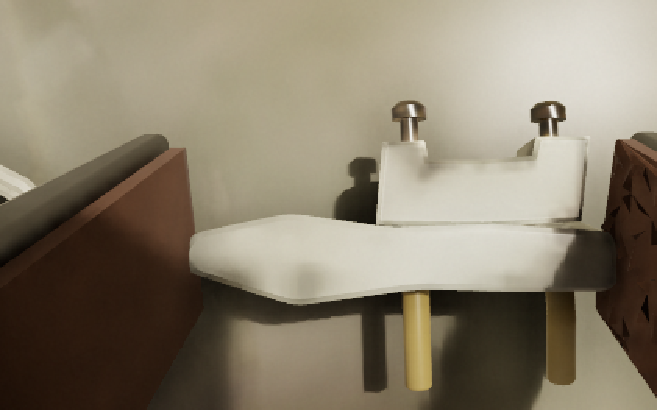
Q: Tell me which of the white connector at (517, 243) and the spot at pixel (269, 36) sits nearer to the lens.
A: The white connector at (517, 243).
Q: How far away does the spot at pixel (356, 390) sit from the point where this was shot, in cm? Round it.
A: 11 cm.
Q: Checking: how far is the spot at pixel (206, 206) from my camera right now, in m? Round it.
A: 0.11 m.
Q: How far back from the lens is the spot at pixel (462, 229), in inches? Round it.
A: 3 in.
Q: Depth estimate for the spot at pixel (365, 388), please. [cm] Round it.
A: 11 cm.
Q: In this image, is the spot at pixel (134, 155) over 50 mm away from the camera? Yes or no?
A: Yes.
